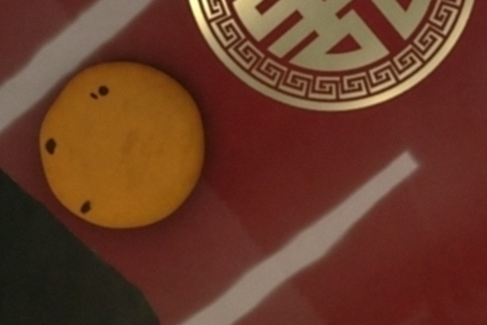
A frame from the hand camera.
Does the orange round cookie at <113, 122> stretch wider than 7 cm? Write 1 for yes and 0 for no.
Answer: 0
